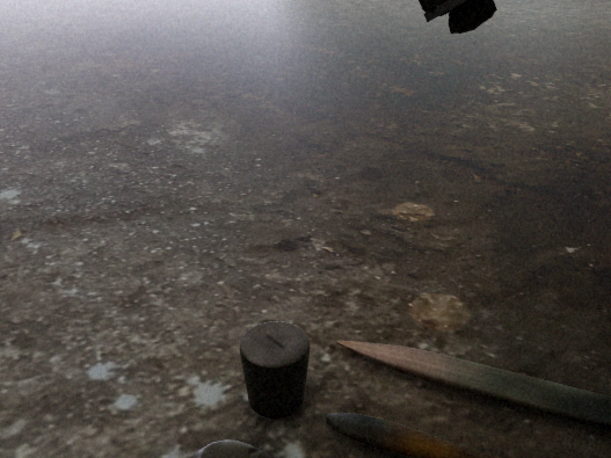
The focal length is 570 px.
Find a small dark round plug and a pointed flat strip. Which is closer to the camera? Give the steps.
Small dark round plug: pixel (279, 344), depth ≈ 27.5 cm
Pointed flat strip: pixel (423, 361), depth ≈ 31.9 cm
Comparison: 27.5 < 31.9
Closer: small dark round plug
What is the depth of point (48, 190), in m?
0.495
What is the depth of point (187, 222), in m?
0.455
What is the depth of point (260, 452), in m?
0.262
